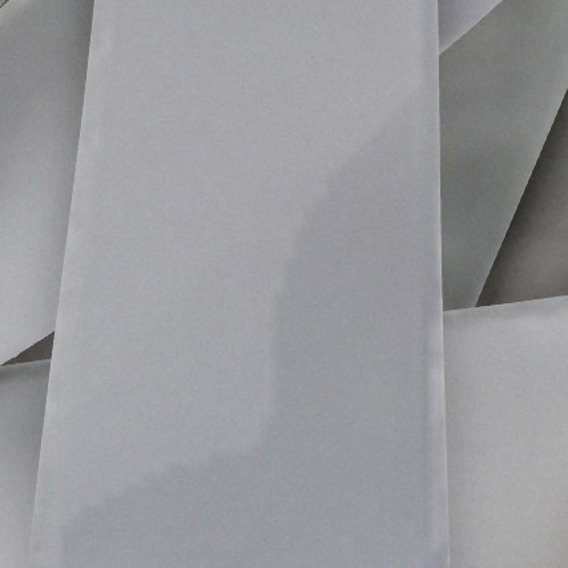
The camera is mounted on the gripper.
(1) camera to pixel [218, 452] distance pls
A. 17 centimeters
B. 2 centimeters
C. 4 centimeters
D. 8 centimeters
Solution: D
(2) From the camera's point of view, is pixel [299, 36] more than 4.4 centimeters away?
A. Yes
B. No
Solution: A
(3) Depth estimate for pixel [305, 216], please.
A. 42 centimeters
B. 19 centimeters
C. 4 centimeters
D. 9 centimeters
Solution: D
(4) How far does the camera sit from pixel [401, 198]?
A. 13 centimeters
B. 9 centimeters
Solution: B
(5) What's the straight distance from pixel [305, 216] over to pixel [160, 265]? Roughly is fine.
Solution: 1 centimeter
